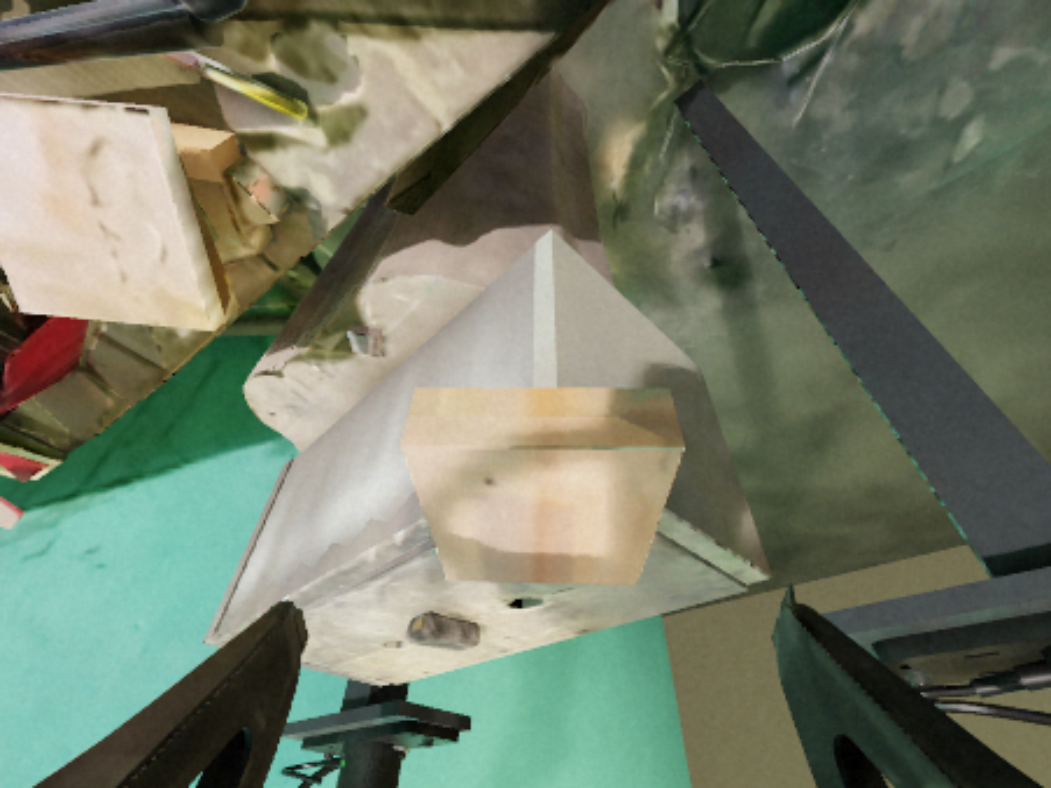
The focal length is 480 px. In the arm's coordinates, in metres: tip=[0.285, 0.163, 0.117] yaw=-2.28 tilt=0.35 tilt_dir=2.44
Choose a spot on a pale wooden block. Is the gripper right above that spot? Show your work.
Pale wooden block: at (558, 458)
Going straight down, the gripper lands at: (538, 453)
Error right in the image ≈ 0.006 m
Error up in the image ≈ -0.002 m
Image right, in the arm's axes = (cos(yaw), sin(yaw)) = (cos(-2.28), sin(-2.28)) = (-0.651, -0.759)
Image up, in the arm's axes = (-sin(yaw), cos(yaw)) = (0.759, -0.651)
Move = error right × image right + error up × image up = 0.006 × (-0.651, -0.759) + (-0.002) × (0.759, -0.651) = (-0.005, -0.003) m
Target = tip + move = (0.285, 0.163) + (-0.005, -0.003) = (0.280, 0.160) m
Distance to move = √((-0.005)² + (-0.003)²) = 0.006 m
Lined up (within 0.02 m)? 0.006 < 0.02, so yes
